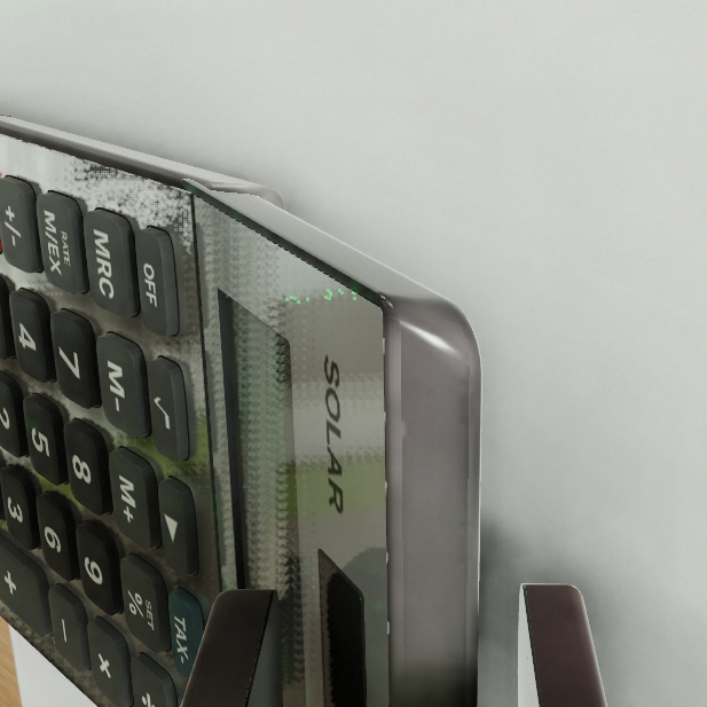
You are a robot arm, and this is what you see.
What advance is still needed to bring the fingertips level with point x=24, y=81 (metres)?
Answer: 0.091 m in the pointing direction.
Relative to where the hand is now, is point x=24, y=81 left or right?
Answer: It's left for point x=24, y=81.
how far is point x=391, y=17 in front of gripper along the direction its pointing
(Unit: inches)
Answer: 1.1 in in the pointing direction.
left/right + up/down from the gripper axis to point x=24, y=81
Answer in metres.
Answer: It's 0.065 m left and 0.051 m up in the gripper's frame.
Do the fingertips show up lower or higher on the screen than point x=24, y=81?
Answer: The fingertips are lower in the frame.
